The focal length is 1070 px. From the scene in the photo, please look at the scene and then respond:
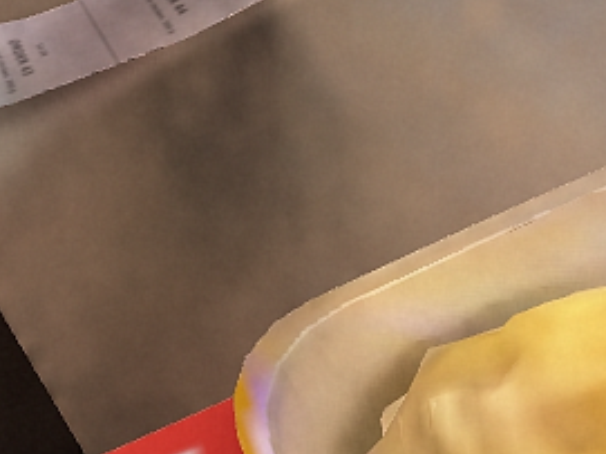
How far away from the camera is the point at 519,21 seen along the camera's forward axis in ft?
1.116

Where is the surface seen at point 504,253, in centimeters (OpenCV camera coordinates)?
(3.2, 0.4, 16.9)

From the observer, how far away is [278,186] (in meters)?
0.317

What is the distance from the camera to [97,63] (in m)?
0.378

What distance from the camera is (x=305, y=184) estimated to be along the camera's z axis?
315mm

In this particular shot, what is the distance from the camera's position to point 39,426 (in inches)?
41.96

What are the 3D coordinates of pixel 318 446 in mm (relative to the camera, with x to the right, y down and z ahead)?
(2, 34, 166)

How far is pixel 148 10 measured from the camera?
1.310 feet

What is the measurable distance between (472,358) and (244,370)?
3.5 centimetres

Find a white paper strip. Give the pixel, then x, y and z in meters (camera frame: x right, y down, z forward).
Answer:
(133, 3), at (-0.063, -0.083, 0.405)

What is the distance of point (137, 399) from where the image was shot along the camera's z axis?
0.906 feet

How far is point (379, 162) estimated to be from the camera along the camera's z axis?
0.313 metres
